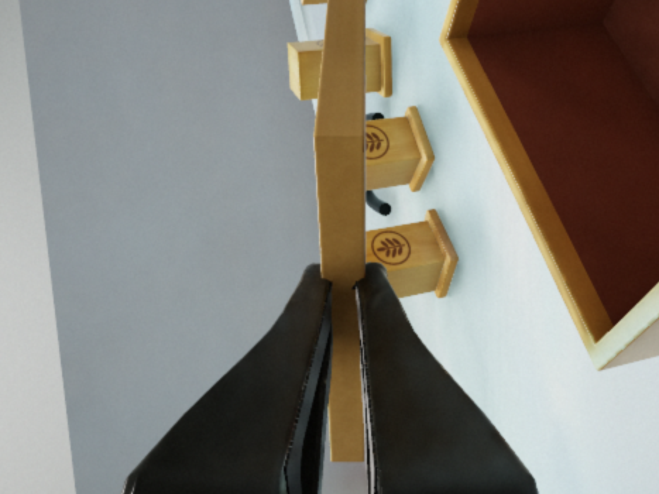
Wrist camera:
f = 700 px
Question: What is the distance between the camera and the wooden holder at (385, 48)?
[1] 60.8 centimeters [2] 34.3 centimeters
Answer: [1] 60.8 centimeters

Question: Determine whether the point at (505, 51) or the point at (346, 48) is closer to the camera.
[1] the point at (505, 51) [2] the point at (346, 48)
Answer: [2] the point at (346, 48)

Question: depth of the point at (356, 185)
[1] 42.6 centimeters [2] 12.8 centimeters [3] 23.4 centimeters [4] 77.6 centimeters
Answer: [2] 12.8 centimeters

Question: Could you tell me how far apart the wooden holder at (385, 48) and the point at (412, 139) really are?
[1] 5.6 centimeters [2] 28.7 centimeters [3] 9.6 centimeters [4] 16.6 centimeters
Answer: [3] 9.6 centimeters

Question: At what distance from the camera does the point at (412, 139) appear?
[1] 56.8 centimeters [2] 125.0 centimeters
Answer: [1] 56.8 centimeters

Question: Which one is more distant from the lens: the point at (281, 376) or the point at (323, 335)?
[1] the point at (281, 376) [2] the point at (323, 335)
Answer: [2] the point at (323, 335)

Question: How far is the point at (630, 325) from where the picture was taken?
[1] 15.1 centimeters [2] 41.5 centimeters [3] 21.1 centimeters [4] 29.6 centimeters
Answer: [3] 21.1 centimeters

